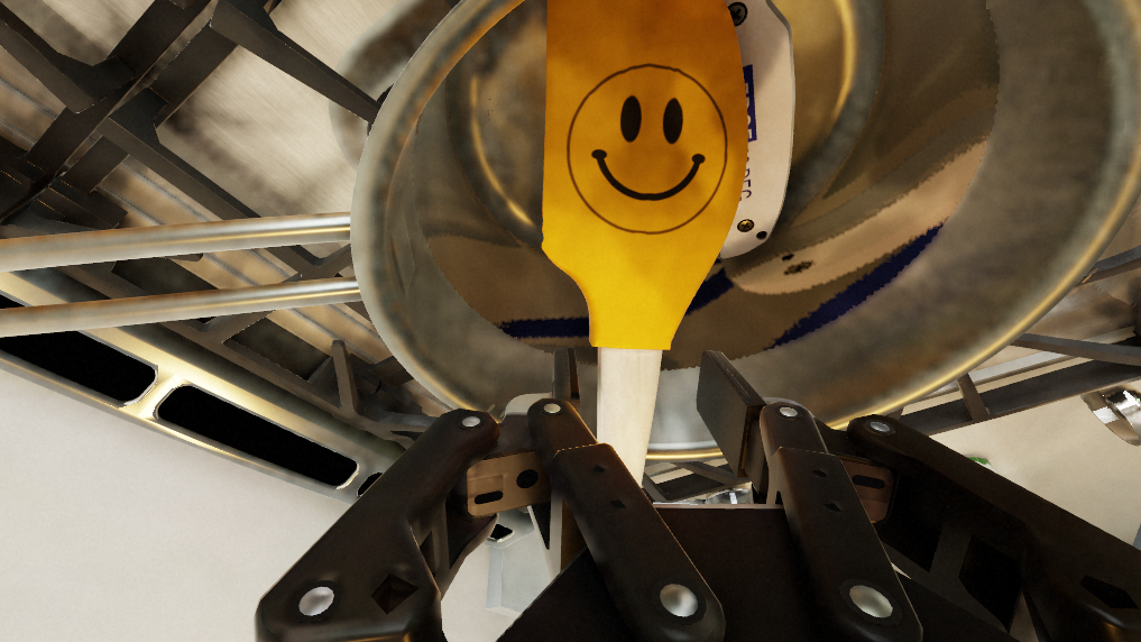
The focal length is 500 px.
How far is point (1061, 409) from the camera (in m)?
0.451
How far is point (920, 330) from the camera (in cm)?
15.6
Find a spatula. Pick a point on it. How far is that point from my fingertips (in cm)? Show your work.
Where the fingertips would meet: pixel (635, 376), depth ≈ 16.7 cm
Spatula: pixel (660, 183), depth ≈ 14.8 cm
Ahead = object depth - fingertip depth = 14.8 - 16.7 = -1.9 cm
Right of the fingertips ≈ 0.5 cm
Down from the fingertips ≈ -6.1 cm
Total distance = √(ahead² + right² + down²) = √((-1.9)² + 0.5² + (-6.1)²) = 6.4 cm
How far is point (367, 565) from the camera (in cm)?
7.3
